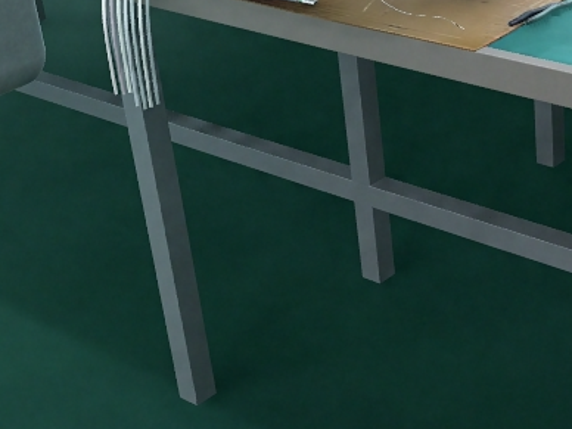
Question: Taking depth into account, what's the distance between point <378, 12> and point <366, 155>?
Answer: 0.97 m.

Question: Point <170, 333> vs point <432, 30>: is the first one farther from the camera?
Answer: Yes.

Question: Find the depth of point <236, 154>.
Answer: 2.49 m.

